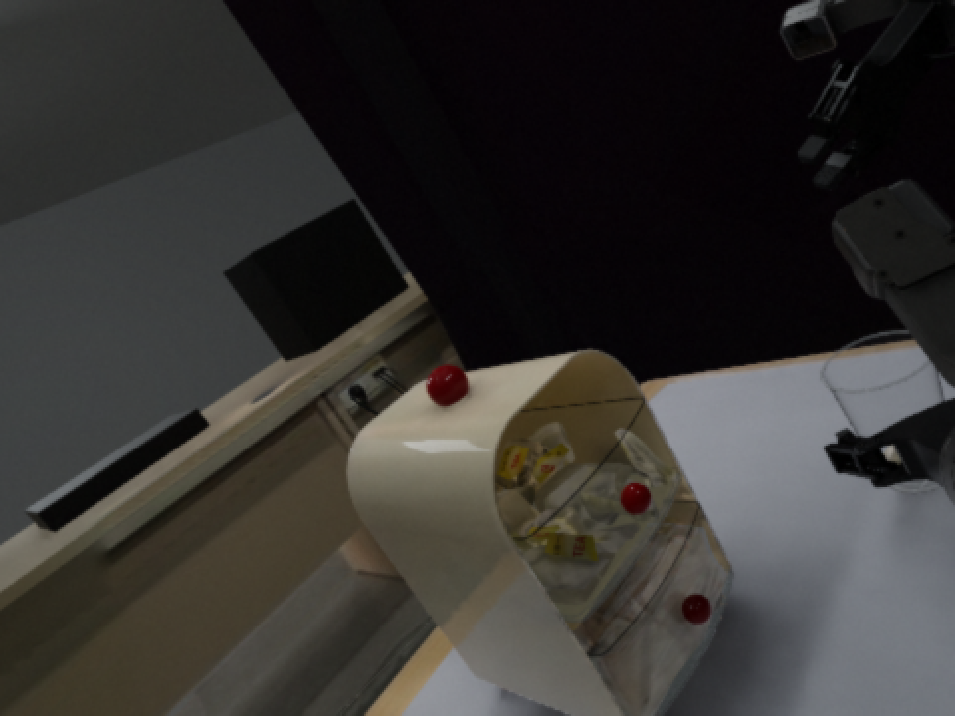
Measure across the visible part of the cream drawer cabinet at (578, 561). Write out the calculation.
Physical size ≈ 22.7 cm
Endpoints: (437, 366), (676, 697)
Size in pixels = √((676 - 437)² + (697 - 366)²) = 408 px
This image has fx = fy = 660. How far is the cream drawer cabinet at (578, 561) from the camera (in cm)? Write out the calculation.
Depth = focal length · physical size / size in pixels = 660 · 22.7 / 408 = 36.7 cm
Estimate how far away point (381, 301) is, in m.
2.24
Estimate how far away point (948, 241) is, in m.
0.28
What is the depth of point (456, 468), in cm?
33.6
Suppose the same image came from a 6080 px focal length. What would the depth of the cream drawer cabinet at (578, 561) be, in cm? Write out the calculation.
Depth = focal length · physical size / size in pixels = 6080 · 22.7 / 408 = 338.3 cm
